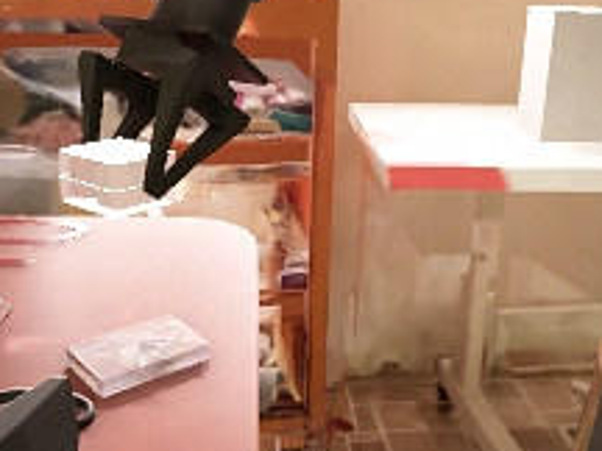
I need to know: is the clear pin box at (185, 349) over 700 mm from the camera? no
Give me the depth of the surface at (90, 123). That's 480 mm.
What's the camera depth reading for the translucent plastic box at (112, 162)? Depth: 435 mm.
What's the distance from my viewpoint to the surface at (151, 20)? 464 mm, roughly.
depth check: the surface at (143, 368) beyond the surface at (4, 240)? no
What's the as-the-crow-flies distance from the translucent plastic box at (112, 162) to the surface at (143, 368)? approx 130 mm
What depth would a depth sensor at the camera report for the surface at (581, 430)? That's 1499 mm.
